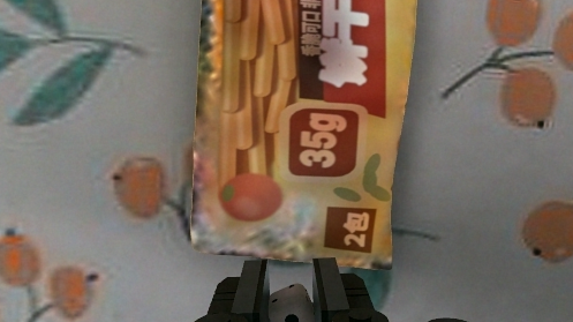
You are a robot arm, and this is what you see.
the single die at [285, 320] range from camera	149 mm
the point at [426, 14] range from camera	196 mm
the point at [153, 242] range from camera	213 mm
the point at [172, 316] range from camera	218 mm
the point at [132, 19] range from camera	199 mm
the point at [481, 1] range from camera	194 mm
